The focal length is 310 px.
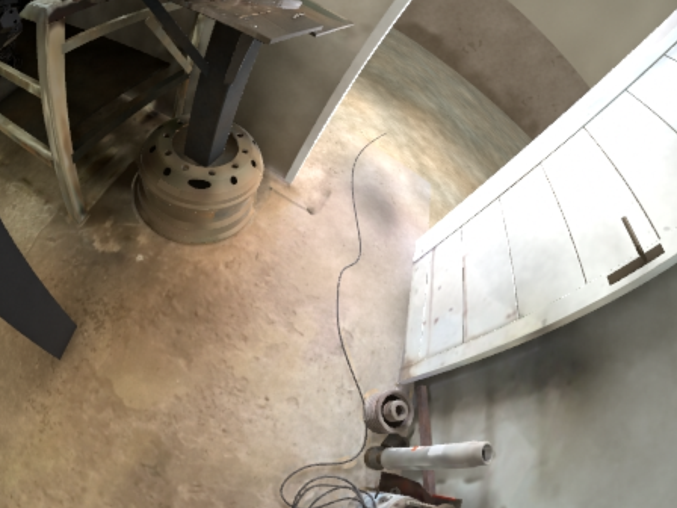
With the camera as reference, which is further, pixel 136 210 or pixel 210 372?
pixel 136 210

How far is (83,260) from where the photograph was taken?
898mm

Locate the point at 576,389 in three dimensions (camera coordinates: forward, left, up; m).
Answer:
(0.616, -0.650, -0.373)

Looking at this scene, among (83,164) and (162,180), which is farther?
(83,164)

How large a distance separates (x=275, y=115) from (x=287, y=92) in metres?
0.136

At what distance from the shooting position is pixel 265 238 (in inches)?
53.16

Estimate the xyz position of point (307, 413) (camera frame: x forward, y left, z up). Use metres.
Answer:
(1.040, 0.121, -0.588)

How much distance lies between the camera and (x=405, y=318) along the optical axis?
149.6 centimetres

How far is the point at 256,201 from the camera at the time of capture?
1.397 meters

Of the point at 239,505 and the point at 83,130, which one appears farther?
the point at 83,130

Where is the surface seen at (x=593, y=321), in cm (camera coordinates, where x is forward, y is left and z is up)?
(66.7, -73.4, -19.3)

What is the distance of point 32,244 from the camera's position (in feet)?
2.609

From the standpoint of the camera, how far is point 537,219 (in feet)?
3.122

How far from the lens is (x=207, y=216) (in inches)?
43.47

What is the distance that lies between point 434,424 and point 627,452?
770 mm

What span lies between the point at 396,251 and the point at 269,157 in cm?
85.4

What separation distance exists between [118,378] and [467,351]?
3.924ft

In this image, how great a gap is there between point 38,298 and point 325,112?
1.233 meters

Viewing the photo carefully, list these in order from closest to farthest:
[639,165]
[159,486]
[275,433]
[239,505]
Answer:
[639,165]
[159,486]
[239,505]
[275,433]

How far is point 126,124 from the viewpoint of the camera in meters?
1.263

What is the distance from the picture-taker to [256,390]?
1.002 metres

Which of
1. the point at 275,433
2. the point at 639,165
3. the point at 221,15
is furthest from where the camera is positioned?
the point at 275,433

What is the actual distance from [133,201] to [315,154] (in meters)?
1.075
